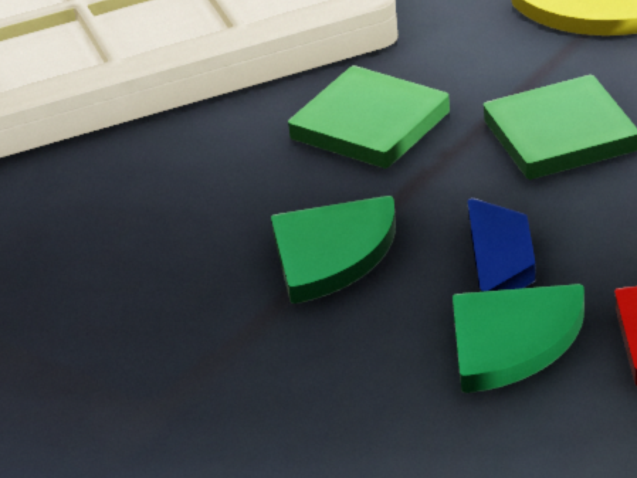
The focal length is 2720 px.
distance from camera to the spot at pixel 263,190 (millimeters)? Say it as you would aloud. Five hundred fifty-three millimetres.
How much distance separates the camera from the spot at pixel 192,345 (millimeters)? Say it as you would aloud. Five hundred fourteen millimetres.
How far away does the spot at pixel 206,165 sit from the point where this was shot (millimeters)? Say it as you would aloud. Five hundred sixty-two millimetres.
